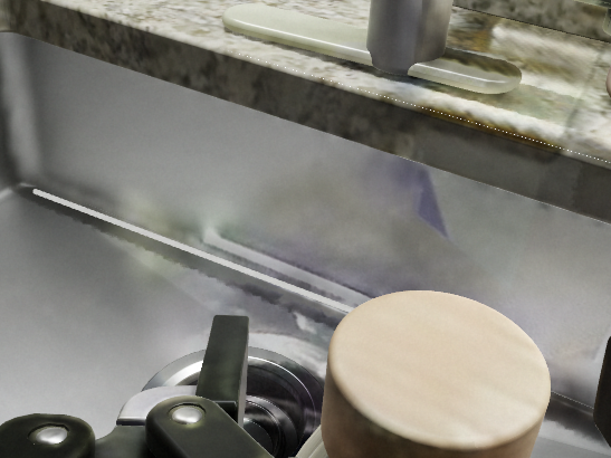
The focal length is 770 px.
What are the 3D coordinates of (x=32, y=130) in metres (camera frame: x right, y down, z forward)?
(-0.214, -0.078, 0.609)

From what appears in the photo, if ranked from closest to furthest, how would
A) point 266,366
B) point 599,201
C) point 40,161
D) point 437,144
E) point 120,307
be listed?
point 599,201 < point 437,144 < point 266,366 < point 120,307 < point 40,161

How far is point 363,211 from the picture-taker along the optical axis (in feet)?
1.58

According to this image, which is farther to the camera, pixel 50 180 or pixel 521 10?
pixel 50 180

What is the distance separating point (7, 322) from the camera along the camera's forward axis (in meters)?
0.50

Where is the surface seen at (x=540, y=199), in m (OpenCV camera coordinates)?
(0.123, -0.016, 0.397)

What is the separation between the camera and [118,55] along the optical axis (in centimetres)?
50.3

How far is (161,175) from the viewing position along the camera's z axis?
1.838 ft

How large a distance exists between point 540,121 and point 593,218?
59 millimetres

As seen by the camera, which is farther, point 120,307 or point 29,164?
point 29,164

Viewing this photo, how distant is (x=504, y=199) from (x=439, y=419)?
29.9 centimetres

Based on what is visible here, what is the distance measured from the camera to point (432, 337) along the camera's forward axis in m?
0.16

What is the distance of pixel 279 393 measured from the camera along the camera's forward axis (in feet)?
1.59

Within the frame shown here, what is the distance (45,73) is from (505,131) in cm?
35.2

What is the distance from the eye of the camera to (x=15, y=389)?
1.491ft

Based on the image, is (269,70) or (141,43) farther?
(141,43)

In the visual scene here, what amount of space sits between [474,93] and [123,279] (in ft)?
0.90

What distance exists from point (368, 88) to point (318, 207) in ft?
0.33

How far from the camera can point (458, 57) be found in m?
0.44

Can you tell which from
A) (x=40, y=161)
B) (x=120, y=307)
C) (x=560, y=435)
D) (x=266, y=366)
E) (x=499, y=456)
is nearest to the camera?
(x=499, y=456)

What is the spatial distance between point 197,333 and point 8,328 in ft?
0.39

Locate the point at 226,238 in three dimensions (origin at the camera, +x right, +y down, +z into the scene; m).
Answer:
(-0.057, 0.007, 0.556)

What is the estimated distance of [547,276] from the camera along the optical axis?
43.5cm
